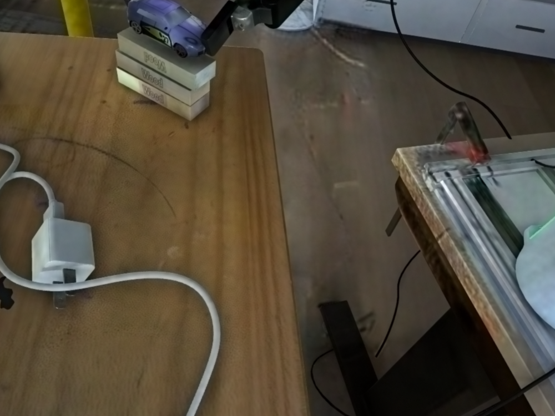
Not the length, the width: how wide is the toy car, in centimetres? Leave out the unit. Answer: 3
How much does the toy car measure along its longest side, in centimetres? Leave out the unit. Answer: 6
